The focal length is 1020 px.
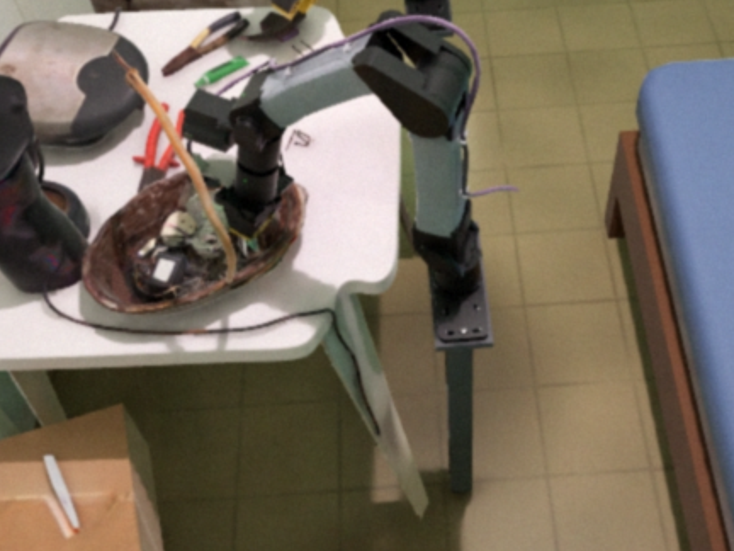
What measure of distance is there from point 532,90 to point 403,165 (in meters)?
0.427

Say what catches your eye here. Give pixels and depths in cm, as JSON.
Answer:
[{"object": "table legs", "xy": [338, 354], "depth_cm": 154.1}, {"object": "brown wicker basket", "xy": [102, 283], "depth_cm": 148.2}, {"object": "brown cardboard box", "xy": [60, 511], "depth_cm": 159.3}]

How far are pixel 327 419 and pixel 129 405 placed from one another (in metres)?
0.431

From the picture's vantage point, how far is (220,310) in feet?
4.883

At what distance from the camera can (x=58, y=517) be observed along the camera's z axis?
1587 millimetres

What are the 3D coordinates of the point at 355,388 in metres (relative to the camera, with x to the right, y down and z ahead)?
(-0.017, 0.178, 1.619)

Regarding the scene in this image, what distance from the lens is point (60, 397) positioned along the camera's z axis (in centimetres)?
226.7

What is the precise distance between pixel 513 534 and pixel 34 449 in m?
0.908

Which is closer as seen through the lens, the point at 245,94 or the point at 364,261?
the point at 245,94

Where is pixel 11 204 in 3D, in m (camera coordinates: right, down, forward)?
(-0.469, -0.093, 1.379)

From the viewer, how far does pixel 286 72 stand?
121.3cm

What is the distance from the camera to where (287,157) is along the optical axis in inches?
64.68

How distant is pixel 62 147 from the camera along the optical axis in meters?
1.672

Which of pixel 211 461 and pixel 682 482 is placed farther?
pixel 211 461

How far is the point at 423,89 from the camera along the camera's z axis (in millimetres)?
1119

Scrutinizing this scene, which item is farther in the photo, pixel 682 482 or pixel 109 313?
pixel 682 482

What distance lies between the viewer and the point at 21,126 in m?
1.363

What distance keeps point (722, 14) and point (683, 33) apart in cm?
14.5
